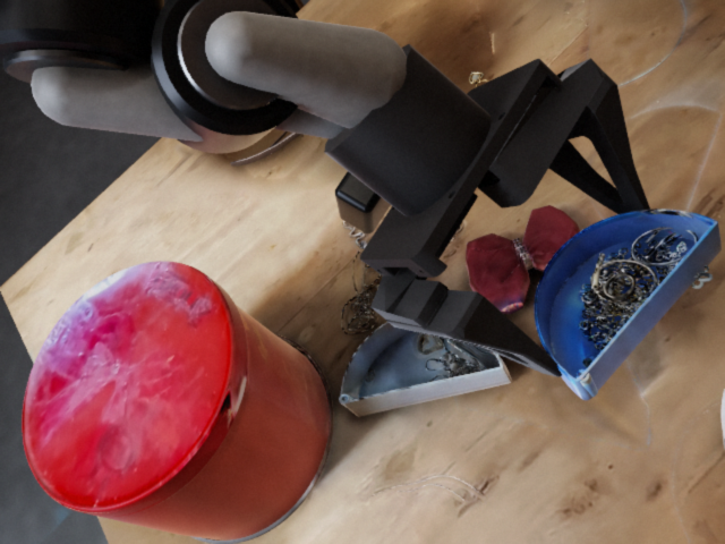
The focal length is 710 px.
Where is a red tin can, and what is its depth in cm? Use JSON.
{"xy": [257, 467], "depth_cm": 38.0}
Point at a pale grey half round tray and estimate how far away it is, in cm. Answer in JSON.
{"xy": [407, 375], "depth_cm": 43.7}
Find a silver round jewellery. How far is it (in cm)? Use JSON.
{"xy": [646, 257], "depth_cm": 34.5}
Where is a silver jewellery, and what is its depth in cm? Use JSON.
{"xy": [606, 296], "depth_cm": 34.4}
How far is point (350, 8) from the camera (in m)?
0.612
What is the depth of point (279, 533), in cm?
42.6
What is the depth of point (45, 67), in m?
0.247
